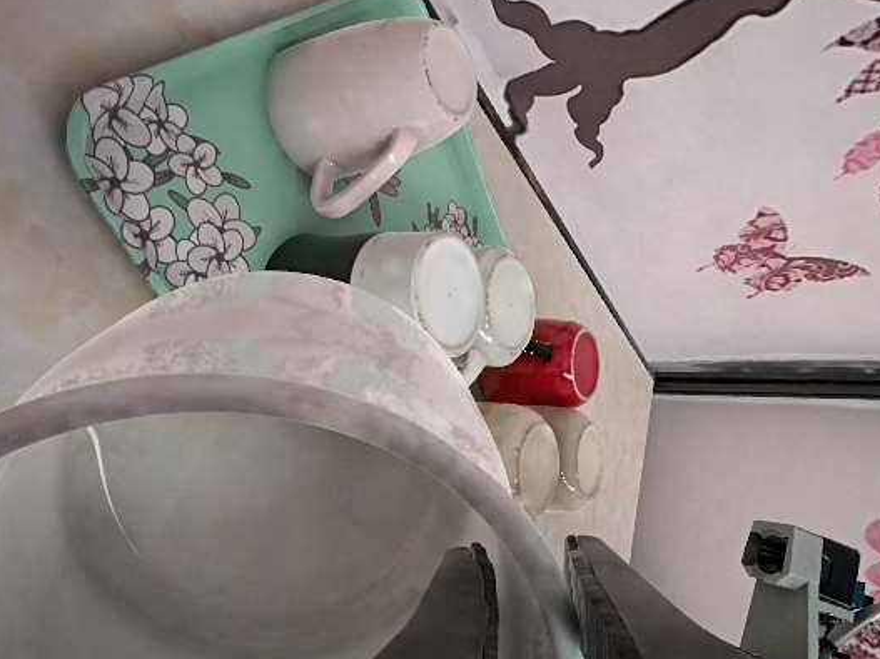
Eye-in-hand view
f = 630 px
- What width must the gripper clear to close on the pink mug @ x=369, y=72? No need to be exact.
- 8 cm, roughly.
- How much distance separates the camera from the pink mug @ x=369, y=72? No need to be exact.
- That's 33 cm.
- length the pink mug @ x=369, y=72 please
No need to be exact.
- 12 cm.
